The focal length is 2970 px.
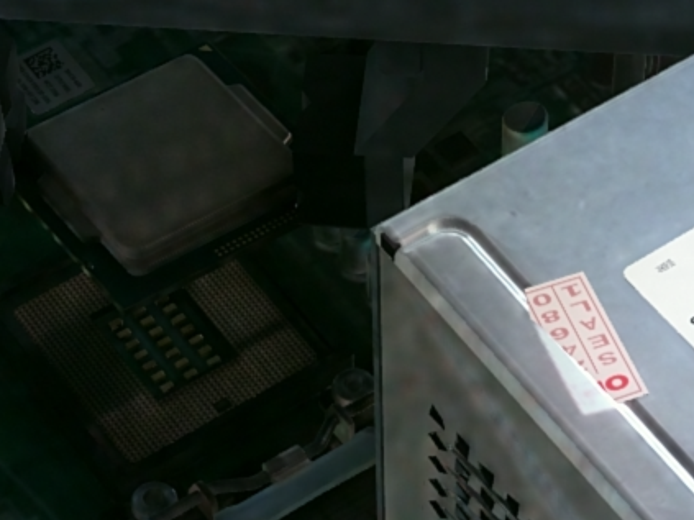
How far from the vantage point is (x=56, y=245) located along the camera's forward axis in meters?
0.468

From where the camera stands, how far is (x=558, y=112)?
1.585ft

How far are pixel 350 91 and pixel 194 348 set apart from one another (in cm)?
7.7

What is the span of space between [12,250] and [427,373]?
185 mm

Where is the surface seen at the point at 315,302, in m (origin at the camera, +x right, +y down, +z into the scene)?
(-0.005, 0.007, 0.460)

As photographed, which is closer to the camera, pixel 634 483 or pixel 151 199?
pixel 634 483

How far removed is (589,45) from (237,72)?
8.2 centimetres

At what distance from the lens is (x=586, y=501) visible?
0.273 m

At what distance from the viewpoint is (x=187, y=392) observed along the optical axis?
0.446 m

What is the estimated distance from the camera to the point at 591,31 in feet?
1.141

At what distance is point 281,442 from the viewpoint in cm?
44.3

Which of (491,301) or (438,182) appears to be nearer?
(491,301)

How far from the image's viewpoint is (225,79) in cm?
41.9

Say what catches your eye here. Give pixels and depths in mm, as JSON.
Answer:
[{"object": "cpu", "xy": [163, 158], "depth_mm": 404}]

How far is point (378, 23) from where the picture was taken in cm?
35.1

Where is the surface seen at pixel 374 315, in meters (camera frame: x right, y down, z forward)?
(0.003, 0.006, 0.297)

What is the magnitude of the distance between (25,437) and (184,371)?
26 mm

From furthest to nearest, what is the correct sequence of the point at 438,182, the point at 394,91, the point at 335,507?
the point at 438,182
the point at 335,507
the point at 394,91
